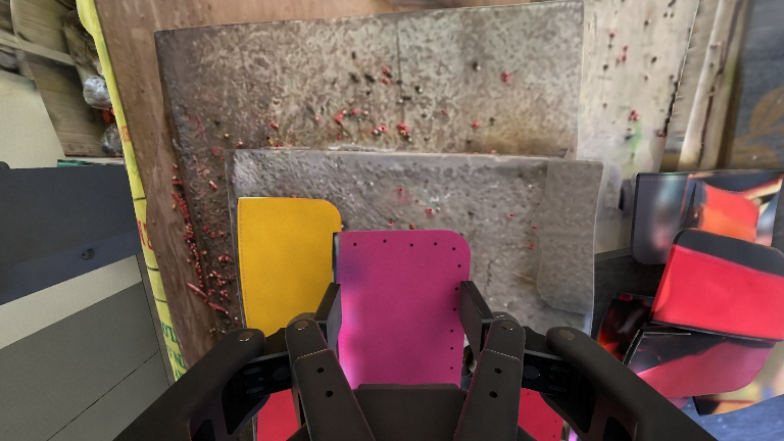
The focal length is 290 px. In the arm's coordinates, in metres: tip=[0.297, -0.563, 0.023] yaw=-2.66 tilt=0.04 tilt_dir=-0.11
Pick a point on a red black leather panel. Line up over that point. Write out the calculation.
Red black leather panel: pixel (695, 297)
Where the gripper would land: (401, 263)
Error right in the image ≈ 0.204 m
Error up in the image ≈ -0.021 m
Image right, in the arm's axes = (cos(yaw), sin(yaw)) = (cos(-2.66), sin(-2.66)) = (-0.886, -0.463)
Image up, in the arm's axes = (-sin(yaw), cos(yaw)) = (0.463, -0.886)
Move = error right × image right + error up × image up = 0.204 × (-0.886, -0.463) + (-0.021) × (0.463, -0.886) = (-0.190, -0.076) m
Target = tip + move = (0.297, -0.563) + (-0.190, -0.076) = (0.107, -0.639) m
Length of the move = √((-0.190)² + (-0.076)²) = 0.205 m
Lined up to begin with (within 0.02 m)? 0.205 ≥ 0.02, so no
